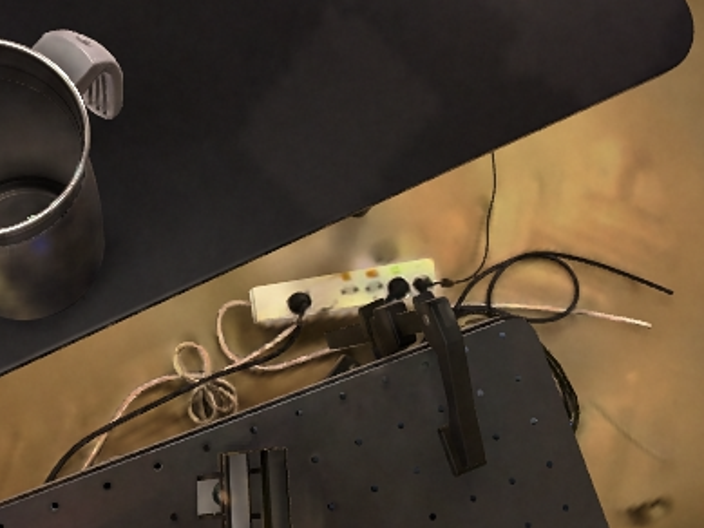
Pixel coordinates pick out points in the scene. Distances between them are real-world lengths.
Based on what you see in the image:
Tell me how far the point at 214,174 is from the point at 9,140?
0.151 m

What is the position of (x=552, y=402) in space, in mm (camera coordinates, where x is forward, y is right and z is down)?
(595, 140, 96)

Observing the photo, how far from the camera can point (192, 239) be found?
0.587 metres

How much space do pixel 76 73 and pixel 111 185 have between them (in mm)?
218

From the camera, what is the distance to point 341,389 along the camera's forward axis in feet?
1.821

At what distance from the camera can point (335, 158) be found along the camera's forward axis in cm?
62.7

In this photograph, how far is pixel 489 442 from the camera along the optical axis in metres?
0.577

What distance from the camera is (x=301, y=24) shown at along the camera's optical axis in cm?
63.8

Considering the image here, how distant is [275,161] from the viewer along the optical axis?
0.613 metres

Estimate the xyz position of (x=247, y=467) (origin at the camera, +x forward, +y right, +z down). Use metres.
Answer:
(0.495, -0.060, 0.117)

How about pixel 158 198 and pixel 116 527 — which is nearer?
pixel 116 527

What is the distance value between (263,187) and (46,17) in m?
0.190

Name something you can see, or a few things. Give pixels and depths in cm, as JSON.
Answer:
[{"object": "silver metal jug", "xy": [29, 255], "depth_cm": 39.0}]

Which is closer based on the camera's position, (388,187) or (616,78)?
(388,187)

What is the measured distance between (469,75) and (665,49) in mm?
190

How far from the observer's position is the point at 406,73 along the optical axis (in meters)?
0.655

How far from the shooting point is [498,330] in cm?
59.3

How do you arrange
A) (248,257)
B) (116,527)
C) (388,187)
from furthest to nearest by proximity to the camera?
(388,187) > (248,257) > (116,527)
